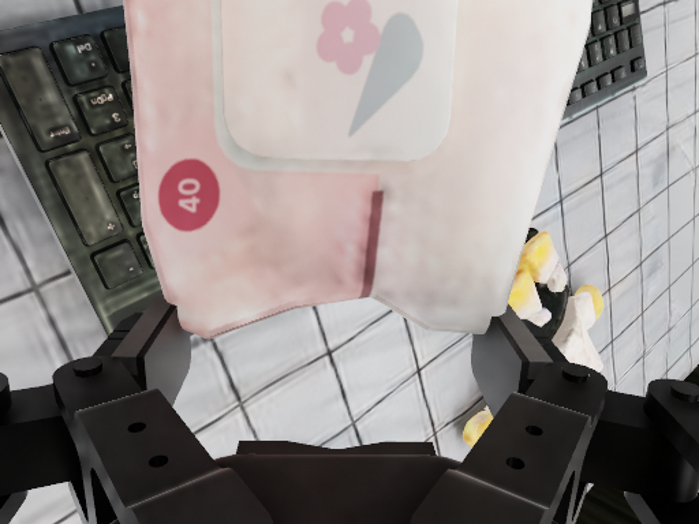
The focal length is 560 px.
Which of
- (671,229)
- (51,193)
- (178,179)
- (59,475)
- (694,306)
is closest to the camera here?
(59,475)

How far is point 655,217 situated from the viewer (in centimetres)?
55.3

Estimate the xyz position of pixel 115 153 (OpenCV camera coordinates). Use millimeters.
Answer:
(-91, -42, 220)

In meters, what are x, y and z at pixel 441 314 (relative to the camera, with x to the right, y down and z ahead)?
(0.023, 0.013, 0.139)

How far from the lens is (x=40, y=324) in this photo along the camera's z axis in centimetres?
23.2

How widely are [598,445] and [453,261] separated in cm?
4.9

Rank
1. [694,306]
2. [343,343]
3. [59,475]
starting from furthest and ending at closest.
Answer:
[694,306]
[343,343]
[59,475]

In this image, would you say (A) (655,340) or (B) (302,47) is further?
(A) (655,340)

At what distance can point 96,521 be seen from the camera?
0.282ft

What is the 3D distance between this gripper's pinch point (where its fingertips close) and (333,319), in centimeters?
17.3

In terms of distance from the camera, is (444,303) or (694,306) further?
(694,306)

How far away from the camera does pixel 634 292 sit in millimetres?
555

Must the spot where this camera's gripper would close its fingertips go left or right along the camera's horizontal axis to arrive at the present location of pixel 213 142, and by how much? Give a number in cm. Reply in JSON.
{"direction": "left", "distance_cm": 2.5}

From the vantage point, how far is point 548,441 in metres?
0.080

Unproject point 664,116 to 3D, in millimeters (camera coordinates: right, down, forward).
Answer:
(294, -136, 524)

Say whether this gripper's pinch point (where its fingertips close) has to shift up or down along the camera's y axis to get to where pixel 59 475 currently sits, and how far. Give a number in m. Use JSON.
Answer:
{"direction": "down", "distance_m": 0.021}

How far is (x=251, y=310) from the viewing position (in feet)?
0.453

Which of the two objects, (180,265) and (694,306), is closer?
(180,265)

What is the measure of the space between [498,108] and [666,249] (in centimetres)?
54.9

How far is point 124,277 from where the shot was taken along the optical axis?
0.227 metres

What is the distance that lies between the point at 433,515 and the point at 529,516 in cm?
1.1

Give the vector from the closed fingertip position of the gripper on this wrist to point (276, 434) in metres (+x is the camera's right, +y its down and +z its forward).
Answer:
(-0.037, 0.080, 0.162)

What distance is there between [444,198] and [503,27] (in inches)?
1.45

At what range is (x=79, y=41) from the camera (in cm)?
20.8

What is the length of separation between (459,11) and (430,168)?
0.032 m

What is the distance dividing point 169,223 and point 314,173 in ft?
0.117

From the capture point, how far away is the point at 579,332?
387 millimetres
